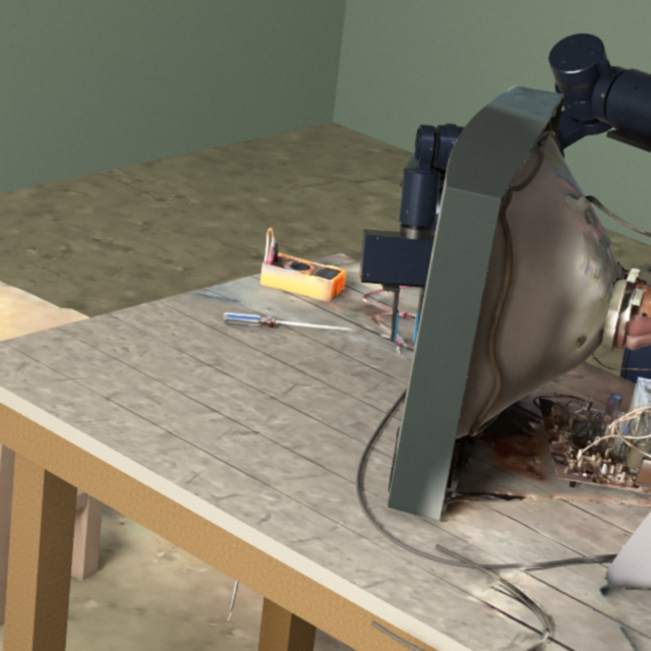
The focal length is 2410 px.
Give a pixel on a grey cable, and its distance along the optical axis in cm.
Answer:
(481,569), 315.5 cm

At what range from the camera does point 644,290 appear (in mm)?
3352

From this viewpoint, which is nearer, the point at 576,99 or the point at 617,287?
the point at 617,287

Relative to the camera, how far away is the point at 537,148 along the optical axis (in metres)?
3.434

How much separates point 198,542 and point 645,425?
66.5 cm

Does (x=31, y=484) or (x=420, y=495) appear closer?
(x=420, y=495)

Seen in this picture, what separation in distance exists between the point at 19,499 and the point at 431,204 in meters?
0.778

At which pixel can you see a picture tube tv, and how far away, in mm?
(508, 178), 3165 mm

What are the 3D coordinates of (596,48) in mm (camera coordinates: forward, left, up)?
(3938, -443, 453)

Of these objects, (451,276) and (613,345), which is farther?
(613,345)

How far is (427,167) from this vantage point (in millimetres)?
3723

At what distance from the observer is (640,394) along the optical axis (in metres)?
3.558

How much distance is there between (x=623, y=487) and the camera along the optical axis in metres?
3.400

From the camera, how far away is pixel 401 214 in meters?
3.749

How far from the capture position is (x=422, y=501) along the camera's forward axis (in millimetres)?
3267

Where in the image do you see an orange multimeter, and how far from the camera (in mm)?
[291, 281], 4008 mm

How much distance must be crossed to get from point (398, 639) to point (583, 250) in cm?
64.3

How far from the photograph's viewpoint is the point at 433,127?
372.2 centimetres

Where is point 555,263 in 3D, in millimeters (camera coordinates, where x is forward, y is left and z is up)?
(3239, -310, 83)

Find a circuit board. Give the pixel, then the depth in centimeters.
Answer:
(625, 437), 353.9 centimeters

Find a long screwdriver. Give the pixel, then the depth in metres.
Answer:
(242,317), 3.847 metres

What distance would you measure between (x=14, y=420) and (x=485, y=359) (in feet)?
2.549
